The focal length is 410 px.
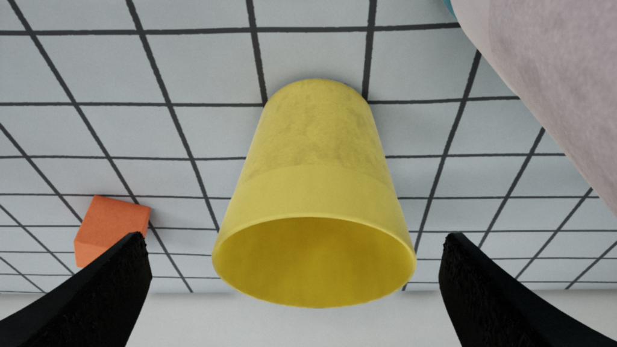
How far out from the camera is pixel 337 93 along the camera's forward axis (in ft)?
0.583

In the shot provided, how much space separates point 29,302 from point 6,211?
0.527ft

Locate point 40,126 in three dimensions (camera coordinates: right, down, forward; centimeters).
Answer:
(-14.2, -2.5, 21.7)

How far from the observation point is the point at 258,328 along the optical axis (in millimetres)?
357

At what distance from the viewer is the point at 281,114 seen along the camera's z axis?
0.560 feet

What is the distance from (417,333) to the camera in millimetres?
343

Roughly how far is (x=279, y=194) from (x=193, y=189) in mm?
137

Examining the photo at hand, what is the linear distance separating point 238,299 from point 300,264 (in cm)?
20.6

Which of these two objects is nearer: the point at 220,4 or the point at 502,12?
the point at 502,12

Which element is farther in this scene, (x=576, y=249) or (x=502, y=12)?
(x=576, y=249)

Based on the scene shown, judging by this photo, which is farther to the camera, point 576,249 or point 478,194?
point 576,249

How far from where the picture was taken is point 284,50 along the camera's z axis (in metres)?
0.176

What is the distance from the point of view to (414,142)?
217 millimetres

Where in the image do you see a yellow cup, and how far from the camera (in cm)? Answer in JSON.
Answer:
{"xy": [275, 234], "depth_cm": 19.6}

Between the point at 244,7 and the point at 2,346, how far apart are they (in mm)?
132

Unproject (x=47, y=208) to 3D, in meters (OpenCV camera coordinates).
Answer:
(-0.177, 0.024, 0.278)

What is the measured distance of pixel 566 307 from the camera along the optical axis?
0.345m

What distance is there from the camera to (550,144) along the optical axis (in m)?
0.215
